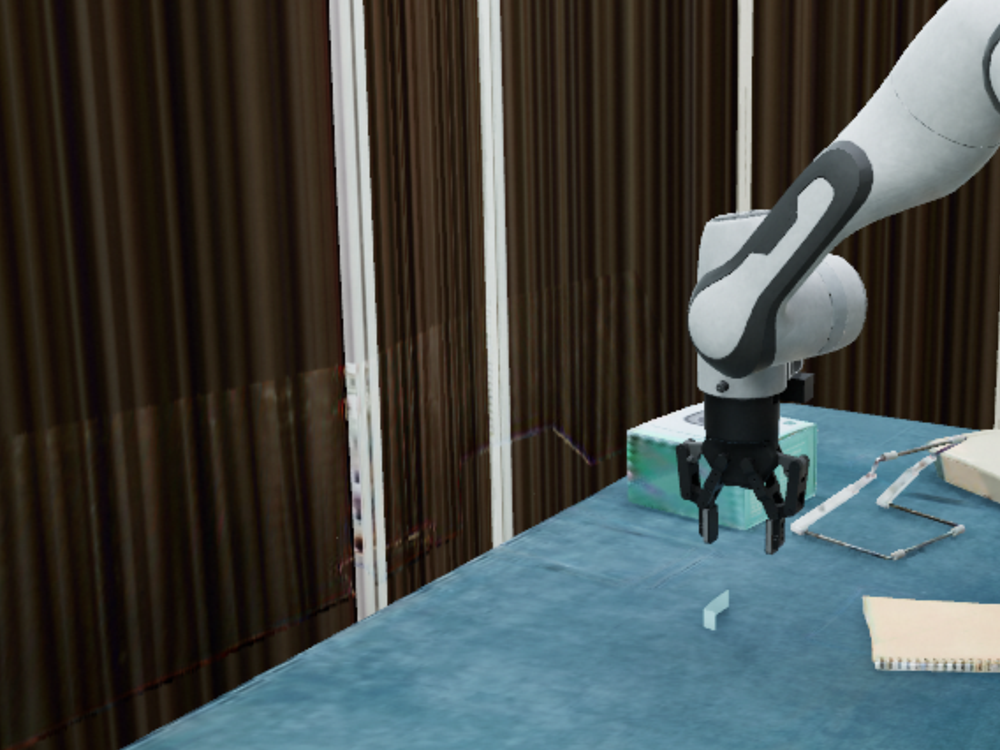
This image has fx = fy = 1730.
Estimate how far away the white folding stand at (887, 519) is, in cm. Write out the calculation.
Physical size ≈ 11.4 cm
Edge pixels: (873, 463), (897, 559)
Size in the image = √((897 - 873)² + (559 - 463)²) = 99 px
Depth = focal length · physical size / size in the image = 1730 · 11.4 / 99 = 199.2 cm
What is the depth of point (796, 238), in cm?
148.1
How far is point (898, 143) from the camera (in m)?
1.43
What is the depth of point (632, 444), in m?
2.16
